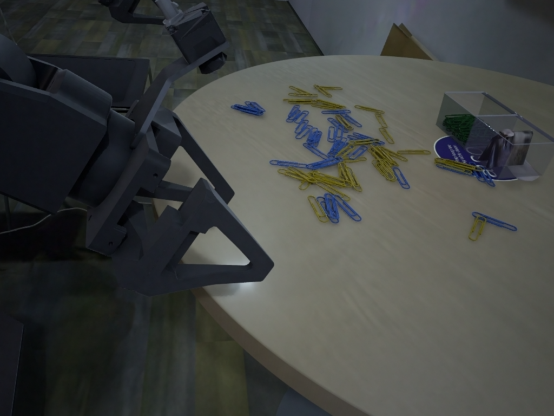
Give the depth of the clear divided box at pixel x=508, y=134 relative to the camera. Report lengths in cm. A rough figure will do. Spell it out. Sixty-two centimetres
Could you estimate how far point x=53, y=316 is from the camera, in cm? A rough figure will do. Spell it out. One hundred thirty centimetres
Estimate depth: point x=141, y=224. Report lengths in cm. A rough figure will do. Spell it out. Twenty-seven centimetres
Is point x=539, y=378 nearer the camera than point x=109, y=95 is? Nope
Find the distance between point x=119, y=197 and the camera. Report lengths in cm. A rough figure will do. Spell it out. Twenty-four centimetres
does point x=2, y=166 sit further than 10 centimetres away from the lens Yep
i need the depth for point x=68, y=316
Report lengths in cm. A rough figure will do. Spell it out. One hundred thirty-one centimetres
